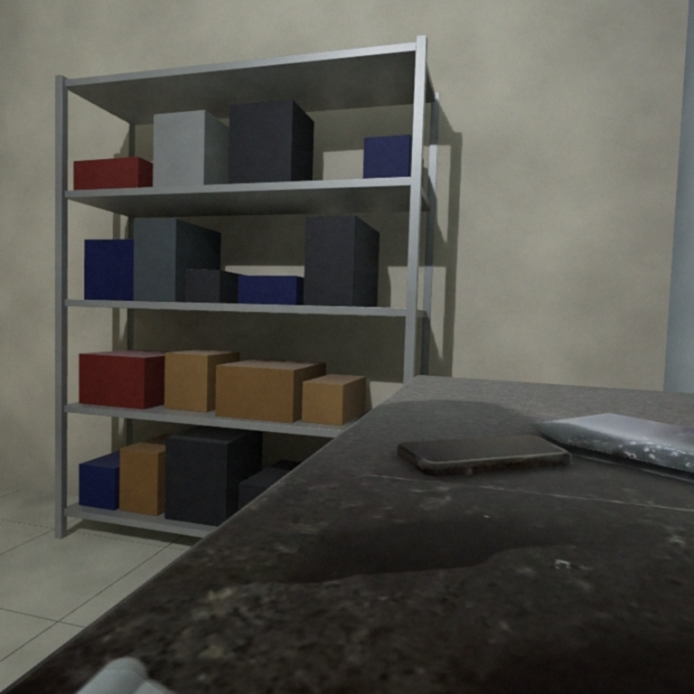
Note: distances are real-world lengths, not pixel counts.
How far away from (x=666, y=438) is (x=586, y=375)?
1.368 meters

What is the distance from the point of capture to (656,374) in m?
1.783

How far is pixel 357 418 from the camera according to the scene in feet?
6.192

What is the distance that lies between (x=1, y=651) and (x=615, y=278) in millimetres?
2104

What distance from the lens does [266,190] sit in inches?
67.44

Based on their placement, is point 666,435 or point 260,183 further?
point 260,183

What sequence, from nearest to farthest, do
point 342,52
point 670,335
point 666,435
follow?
point 666,435
point 342,52
point 670,335

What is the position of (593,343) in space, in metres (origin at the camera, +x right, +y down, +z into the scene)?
(0.856, -0.011, 1.831)

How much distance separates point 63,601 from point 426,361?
1401 mm

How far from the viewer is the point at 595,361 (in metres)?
1.832

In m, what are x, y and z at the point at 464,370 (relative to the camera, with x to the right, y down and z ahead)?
(0.433, 0.085, 1.952)

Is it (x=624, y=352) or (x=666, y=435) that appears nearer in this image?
(x=666, y=435)

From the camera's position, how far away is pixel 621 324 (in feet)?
5.920

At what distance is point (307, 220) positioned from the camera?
171.3 centimetres

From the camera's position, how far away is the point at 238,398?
1.816m

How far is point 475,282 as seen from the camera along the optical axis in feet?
6.320

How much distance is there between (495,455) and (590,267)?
1584 millimetres

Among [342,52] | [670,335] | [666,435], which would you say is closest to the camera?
[666,435]

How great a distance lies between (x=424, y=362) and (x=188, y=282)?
0.900 meters

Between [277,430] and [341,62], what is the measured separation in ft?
3.909

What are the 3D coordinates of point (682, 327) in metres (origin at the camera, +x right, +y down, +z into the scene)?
(1.037, -0.060, 1.627)

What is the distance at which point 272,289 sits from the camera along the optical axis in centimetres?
181.5

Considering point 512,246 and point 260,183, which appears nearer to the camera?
point 260,183
